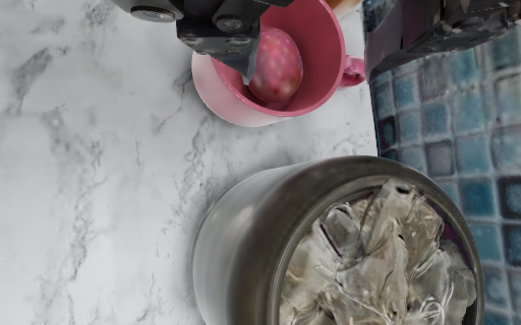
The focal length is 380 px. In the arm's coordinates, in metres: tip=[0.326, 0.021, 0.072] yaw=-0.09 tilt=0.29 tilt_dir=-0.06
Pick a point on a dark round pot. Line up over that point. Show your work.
Dark round pot: at (246, 290)
Spot straight below the gripper: (253, 102)
Offset right in the image ≈ -0.026 m
Offset up in the image ≈ -0.108 m
Image right, in the arm's axes = (cos(yaw), sin(yaw)) = (cos(-0.09), sin(-0.09)) = (0.996, -0.090)
Image up, in the arm's axes = (-sin(yaw), cos(yaw)) = (0.090, 0.996)
Move = offset right × image right + offset up × image up = -0.026 × (0.996, -0.090) + (-0.108) × (0.090, 0.996) = (-0.036, -0.105) m
Target = tip + move = (0.326, 0.021) + (-0.036, -0.105) = (0.290, -0.084) m
Distance to move = √((-0.036)² + (-0.105)²) = 0.111 m
Lined up before the move (within 0.02 m)? 0.111 ≥ 0.02, so no
